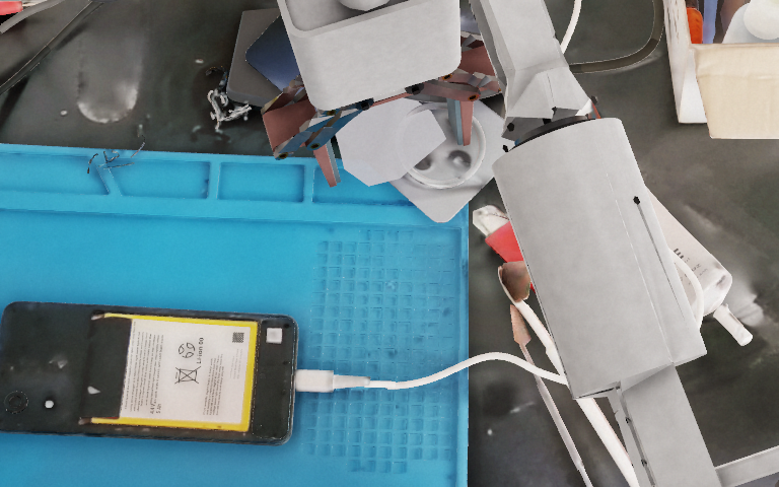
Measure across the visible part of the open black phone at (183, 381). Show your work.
Real size ≈ 7.7 cm
Edges: (181, 441), (187, 309)
Size in the image = √((187 − 181)² + (441 − 309)²) = 132 px
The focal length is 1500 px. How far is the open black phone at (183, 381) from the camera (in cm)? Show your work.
Depth = focal length × real size / size in the image = 1500 × 7.7 / 132 = 87.5 cm
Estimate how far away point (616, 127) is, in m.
0.57
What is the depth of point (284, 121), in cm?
83.4
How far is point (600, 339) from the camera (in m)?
0.55
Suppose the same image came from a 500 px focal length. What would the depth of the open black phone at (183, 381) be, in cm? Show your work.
Depth = focal length × real size / size in the image = 500 × 7.7 / 132 = 29.2 cm
